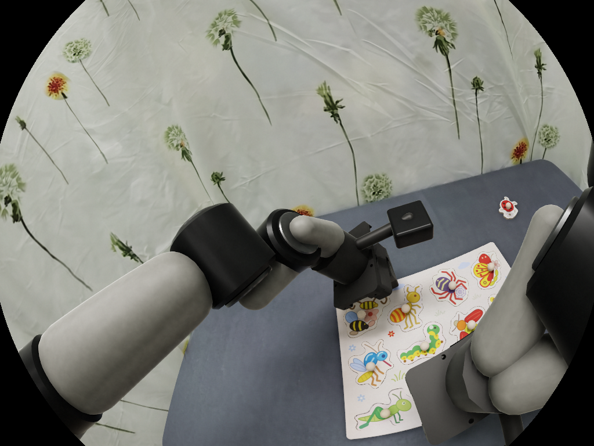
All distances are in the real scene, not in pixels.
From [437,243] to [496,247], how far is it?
11.4 cm

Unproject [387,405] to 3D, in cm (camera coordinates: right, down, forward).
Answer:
(11.0, 22.0, 17.3)

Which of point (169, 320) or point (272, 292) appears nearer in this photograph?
point (169, 320)

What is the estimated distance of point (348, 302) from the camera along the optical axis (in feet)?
0.724

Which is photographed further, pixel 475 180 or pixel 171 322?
pixel 475 180

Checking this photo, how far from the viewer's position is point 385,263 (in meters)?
0.235

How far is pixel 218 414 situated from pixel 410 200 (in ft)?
1.820

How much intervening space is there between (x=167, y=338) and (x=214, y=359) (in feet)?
1.019

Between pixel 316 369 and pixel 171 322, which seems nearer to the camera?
pixel 171 322

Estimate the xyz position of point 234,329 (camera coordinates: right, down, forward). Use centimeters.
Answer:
(-11.9, 20.3, 35.8)

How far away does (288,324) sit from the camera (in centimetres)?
32.7

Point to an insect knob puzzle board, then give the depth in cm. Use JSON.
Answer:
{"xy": [401, 340], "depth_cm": 22.9}

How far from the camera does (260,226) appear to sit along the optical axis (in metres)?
0.180

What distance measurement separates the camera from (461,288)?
23.3cm

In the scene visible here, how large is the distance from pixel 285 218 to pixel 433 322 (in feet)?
0.798

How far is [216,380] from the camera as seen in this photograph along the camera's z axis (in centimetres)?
28.4

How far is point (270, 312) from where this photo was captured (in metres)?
0.359

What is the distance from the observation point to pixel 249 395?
25.0 centimetres
